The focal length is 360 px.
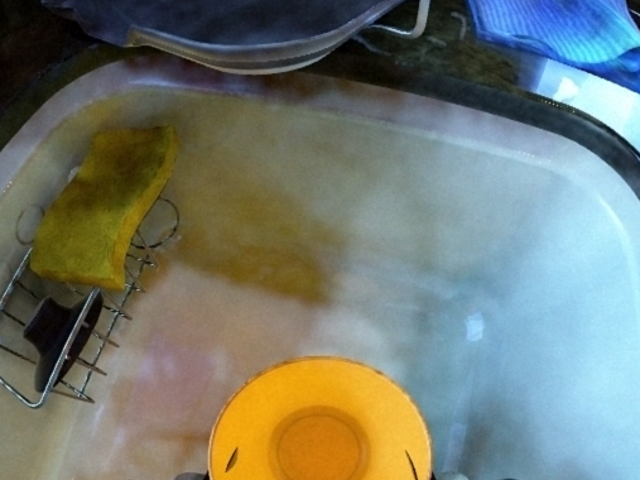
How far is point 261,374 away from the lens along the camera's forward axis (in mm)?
122

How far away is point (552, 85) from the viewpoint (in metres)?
0.18

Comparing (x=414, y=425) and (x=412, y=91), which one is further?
(x=412, y=91)

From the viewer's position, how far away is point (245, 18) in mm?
179

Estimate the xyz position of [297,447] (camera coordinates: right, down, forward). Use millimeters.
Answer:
(-12, 114, 177)

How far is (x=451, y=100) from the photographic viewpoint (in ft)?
0.63

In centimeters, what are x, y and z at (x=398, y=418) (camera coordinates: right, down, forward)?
(3.1, 7.3, 13.3)

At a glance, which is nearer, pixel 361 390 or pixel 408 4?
pixel 361 390

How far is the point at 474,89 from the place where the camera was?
0.595 feet

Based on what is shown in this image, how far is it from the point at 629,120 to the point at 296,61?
221 mm

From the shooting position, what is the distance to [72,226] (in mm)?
182

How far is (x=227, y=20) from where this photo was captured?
17.7cm

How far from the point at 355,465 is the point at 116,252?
6.80 inches

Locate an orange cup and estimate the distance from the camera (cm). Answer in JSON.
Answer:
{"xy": [303, 475], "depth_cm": 16.9}

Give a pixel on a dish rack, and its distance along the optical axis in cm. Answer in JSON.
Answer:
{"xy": [277, 24], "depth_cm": 17.4}

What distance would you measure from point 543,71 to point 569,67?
3.7 cm

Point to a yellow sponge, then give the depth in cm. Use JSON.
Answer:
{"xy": [96, 216], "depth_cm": 18.6}

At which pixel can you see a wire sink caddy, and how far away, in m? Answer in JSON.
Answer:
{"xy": [22, 267], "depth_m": 0.182}

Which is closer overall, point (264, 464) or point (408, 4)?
point (264, 464)

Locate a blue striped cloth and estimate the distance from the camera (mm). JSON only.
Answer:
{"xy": [600, 42], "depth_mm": 191}

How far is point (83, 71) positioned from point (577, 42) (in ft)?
1.24

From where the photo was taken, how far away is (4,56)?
0.20 meters
